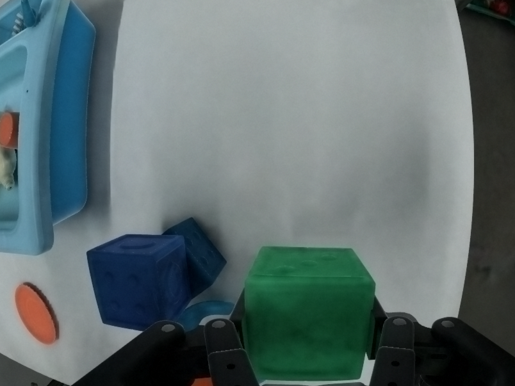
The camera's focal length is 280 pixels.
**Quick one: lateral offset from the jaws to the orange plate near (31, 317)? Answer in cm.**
left by 40.7 centimetres

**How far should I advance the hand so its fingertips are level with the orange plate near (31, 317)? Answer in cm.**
approximately 9.7 centimetres

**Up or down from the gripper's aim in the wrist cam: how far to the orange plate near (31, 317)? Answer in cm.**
down by 12.9 centimetres

